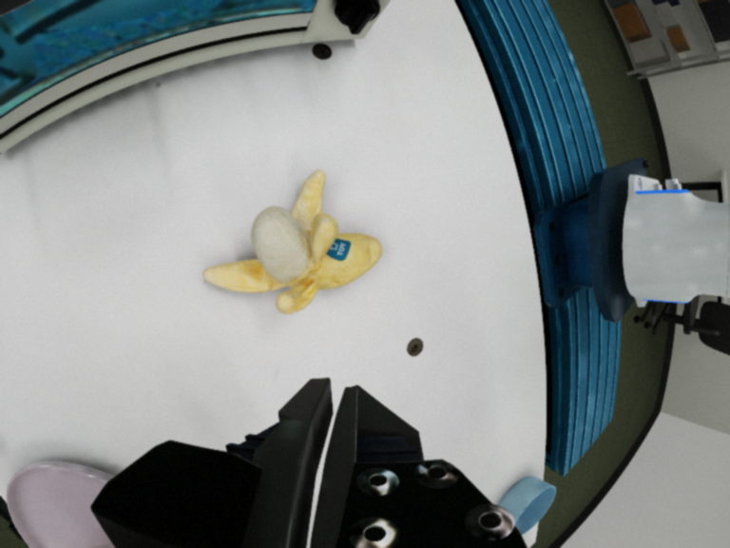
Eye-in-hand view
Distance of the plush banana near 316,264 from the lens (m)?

approx. 0.220m

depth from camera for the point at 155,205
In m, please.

approx. 0.210m

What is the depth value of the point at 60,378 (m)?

approx. 0.180m

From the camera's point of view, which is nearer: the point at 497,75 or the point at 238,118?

the point at 238,118

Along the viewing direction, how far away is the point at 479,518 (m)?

approx. 0.034m

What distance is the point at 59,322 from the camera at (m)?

approx. 0.180m

